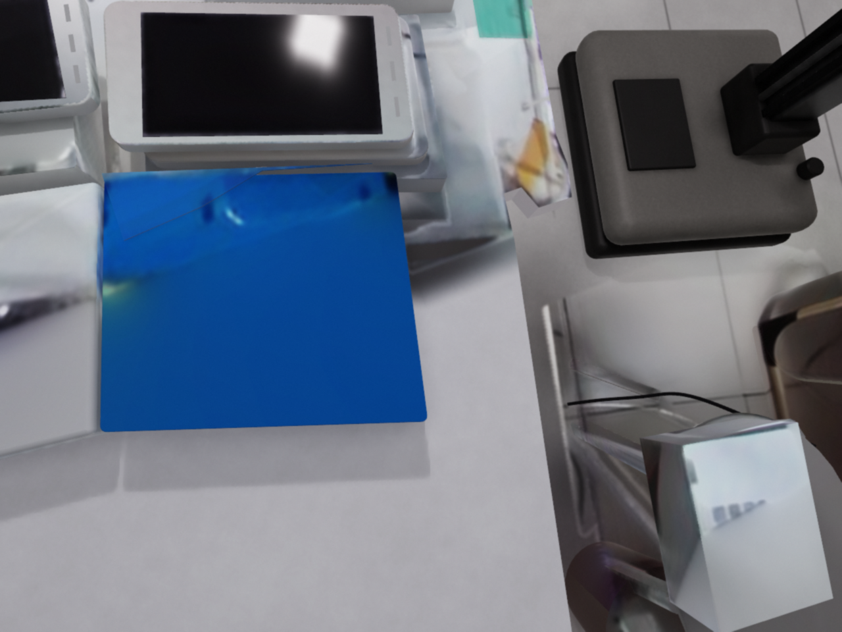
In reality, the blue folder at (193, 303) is 151 mm wide.
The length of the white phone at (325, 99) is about 155 mm.
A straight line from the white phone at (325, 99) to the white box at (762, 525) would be 705 mm long.
